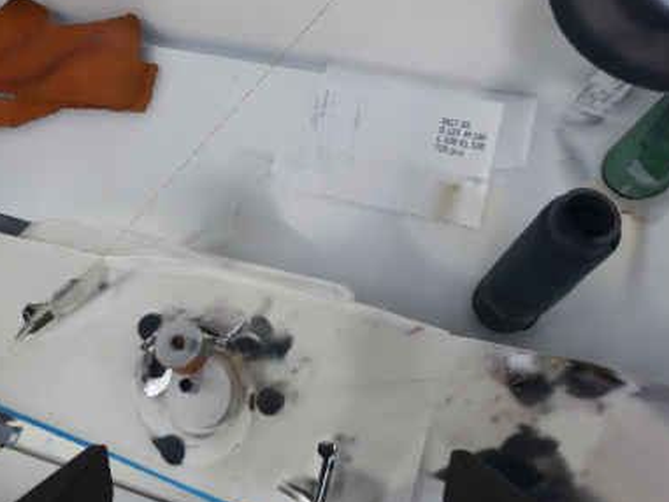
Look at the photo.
Query: So is the dark thread cone @ [580, 220] further from the camera than 8 in, would you say? Return a boolean.
Result: True
Query: What depth does the camera see the orange fabric @ [111, 46] at (inches)? Round it.
Result: 21 in.
Query: Tell me if point [348, 380] is beyond 10 in from the camera. Return a boolean.
Result: False
Query: From where this photo was taken, how far away is point [434, 378] (inches)? Round it.
Result: 9 in.
